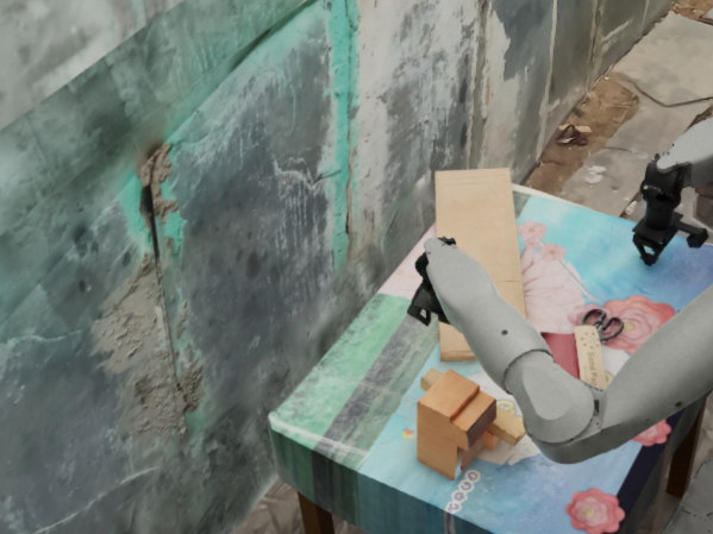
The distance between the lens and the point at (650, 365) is 1.54 metres.
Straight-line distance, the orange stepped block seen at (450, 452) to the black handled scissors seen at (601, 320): 0.50 metres.
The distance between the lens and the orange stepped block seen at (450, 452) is 1.91 metres.
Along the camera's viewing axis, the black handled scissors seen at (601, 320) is 2.22 metres out.
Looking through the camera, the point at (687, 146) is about 2.18 metres away.
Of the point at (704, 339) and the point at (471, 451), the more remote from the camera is the point at (471, 451).
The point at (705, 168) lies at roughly 2.18 metres from the camera.
